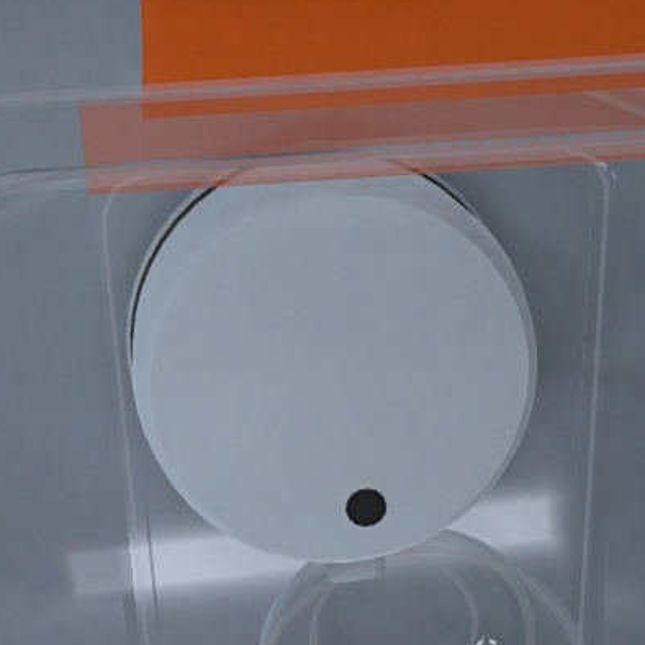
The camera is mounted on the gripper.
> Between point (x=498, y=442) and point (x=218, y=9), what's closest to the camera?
point (x=218, y=9)
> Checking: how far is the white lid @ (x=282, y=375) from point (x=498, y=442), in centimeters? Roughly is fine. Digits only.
5
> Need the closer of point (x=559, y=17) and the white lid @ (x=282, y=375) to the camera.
point (x=559, y=17)
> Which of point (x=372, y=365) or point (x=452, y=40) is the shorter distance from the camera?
point (x=452, y=40)
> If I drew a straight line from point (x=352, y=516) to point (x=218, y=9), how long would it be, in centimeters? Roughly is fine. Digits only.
12
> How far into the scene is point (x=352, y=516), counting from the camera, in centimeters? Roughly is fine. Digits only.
21
